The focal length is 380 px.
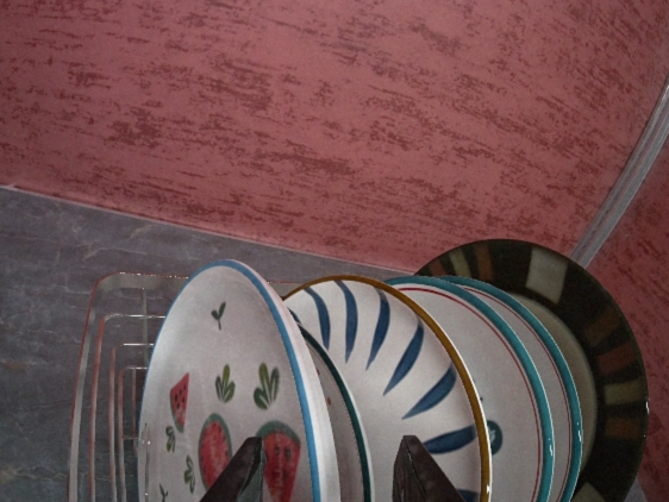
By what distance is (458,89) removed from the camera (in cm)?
41.3

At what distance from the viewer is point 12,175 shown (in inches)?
15.78

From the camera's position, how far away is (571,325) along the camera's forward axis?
0.177m

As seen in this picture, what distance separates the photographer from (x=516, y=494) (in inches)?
5.26

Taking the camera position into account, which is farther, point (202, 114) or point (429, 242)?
point (429, 242)

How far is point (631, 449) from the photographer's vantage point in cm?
12.3

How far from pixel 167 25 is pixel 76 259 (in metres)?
0.276

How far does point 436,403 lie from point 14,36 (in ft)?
1.828

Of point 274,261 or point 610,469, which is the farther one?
point 274,261

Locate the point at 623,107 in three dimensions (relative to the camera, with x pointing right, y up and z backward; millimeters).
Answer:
(469, 225, -451)

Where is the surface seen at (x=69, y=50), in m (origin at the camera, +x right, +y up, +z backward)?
(-0.308, 0.232, -0.317)

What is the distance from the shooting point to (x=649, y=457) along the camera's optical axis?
0.387m

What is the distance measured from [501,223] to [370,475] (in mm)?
525

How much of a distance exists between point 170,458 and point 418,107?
43.0 cm

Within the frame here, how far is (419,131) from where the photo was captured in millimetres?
444

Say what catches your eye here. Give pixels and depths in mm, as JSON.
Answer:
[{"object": "wire dish rack", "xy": [99, 288], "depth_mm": 209}]

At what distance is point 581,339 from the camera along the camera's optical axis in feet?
0.559

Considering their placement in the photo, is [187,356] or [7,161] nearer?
[187,356]
